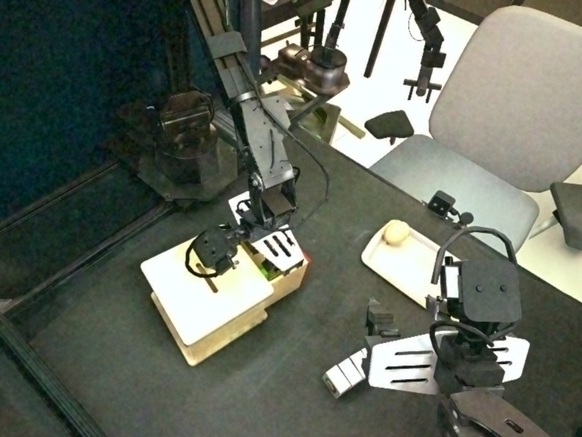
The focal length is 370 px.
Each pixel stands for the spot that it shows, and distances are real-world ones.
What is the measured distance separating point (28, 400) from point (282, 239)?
37.2 cm

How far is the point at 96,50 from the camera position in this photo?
71.0cm

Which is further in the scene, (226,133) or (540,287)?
(226,133)

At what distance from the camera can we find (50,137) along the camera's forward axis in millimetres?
706

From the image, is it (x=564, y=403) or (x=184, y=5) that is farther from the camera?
(x=564, y=403)

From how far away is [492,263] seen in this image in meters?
0.290

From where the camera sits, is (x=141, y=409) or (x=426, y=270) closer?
(x=141, y=409)

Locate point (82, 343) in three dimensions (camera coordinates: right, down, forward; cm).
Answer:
(-33.2, 19.8, 59.0)

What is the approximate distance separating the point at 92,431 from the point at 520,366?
0.539 m

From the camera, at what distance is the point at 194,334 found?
20.15 inches

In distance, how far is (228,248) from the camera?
0.501m

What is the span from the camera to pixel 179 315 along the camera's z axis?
0.525 metres

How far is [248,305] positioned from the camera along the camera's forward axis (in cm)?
54.7

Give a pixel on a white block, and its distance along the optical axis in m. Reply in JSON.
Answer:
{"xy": [344, 368], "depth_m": 0.581}

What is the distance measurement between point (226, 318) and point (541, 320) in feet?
2.005

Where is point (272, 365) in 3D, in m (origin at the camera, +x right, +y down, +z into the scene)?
(-0.030, 0.240, 0.606)

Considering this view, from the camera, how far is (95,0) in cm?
68.3

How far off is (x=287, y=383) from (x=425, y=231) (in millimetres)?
445
